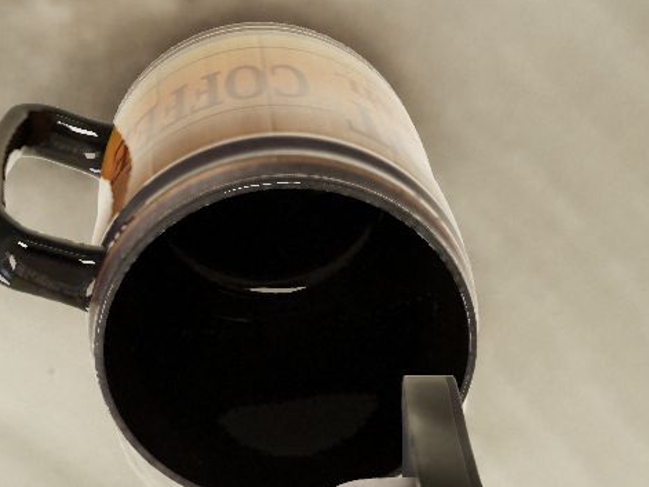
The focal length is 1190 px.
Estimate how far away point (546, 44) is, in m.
0.339
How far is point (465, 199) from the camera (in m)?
0.363
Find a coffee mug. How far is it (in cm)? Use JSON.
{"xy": [288, 217], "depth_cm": 35.4}
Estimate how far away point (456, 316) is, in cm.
29.2
